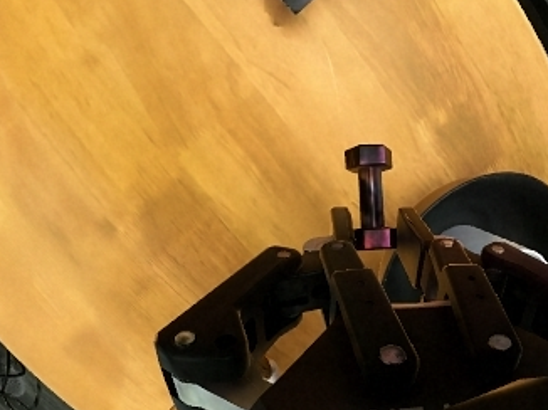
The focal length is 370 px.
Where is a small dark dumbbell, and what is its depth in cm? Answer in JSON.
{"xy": [368, 239], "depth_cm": 16.0}
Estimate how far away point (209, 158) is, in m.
0.262
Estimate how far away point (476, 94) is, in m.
0.271
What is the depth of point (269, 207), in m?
0.277
